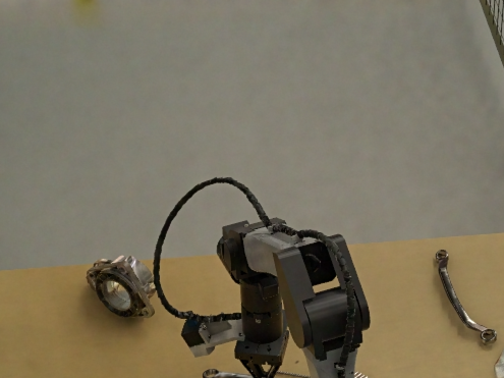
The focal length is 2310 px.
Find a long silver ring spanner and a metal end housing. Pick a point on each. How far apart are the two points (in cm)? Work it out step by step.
Long silver ring spanner: at (443, 268), depth ≈ 350.4 cm
Metal end housing: at (126, 272), depth ≈ 339.8 cm
Offset across the image ≈ 47.1 cm
Depth offset = 350.4 - 339.8 = 10.6 cm
Total distance = sqrt(offset across the image^2 + depth offset^2) = sqrt(47.1^2 + 10.6^2) = 48.3 cm
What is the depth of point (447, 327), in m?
3.438
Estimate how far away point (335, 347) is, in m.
2.911
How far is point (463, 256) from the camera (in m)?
3.556
